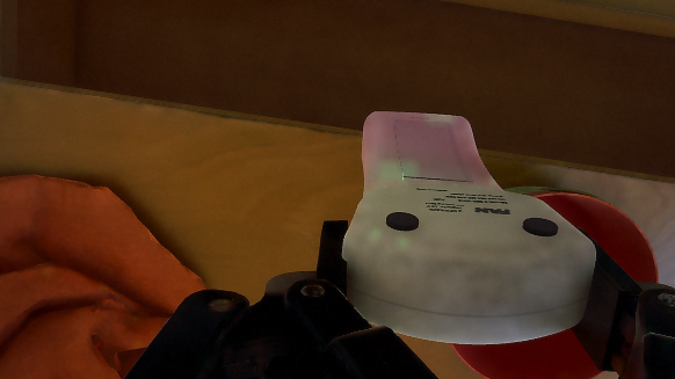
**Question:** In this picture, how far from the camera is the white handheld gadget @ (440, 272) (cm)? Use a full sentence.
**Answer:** In camera coordinates, the white handheld gadget @ (440, 272) has a depth of 12.8cm.

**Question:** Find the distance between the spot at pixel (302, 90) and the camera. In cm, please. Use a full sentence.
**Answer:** The estimated depth of the spot at pixel (302, 90) from the camera is 55.1cm.

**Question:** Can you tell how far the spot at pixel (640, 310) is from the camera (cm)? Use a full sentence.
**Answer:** Measured from the camera, the spot at pixel (640, 310) is 11.6cm away.

